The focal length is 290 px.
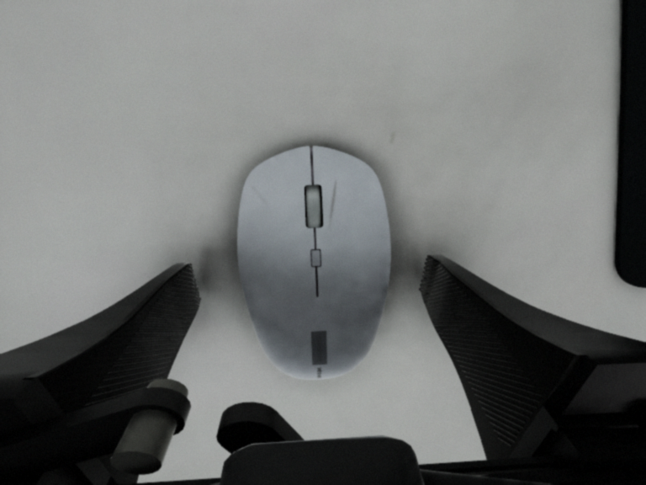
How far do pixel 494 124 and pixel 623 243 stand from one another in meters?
0.089

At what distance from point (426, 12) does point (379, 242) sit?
92 mm

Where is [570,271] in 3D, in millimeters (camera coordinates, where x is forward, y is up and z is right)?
(143, -15, 124)

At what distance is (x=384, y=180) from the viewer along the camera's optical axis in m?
0.127

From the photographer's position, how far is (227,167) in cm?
12.2

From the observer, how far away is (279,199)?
0.348 ft

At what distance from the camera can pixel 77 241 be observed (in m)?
0.126

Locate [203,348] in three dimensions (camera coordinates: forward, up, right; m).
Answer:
(0.142, -0.052, -0.059)

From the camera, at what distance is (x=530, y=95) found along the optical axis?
121 mm

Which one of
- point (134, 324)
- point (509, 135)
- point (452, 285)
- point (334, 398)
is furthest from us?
point (334, 398)

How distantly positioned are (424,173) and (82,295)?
165mm

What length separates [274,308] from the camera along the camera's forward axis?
10.6cm

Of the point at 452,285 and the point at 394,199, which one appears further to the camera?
the point at 394,199

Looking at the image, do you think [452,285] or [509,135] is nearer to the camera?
[452,285]

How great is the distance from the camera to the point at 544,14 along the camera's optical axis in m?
0.114

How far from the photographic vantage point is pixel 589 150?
5.06 inches

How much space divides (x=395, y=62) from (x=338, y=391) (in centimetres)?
15.8

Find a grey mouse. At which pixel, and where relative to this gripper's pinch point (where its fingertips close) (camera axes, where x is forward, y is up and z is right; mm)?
(299, 244), offset (-22, 13, -4)
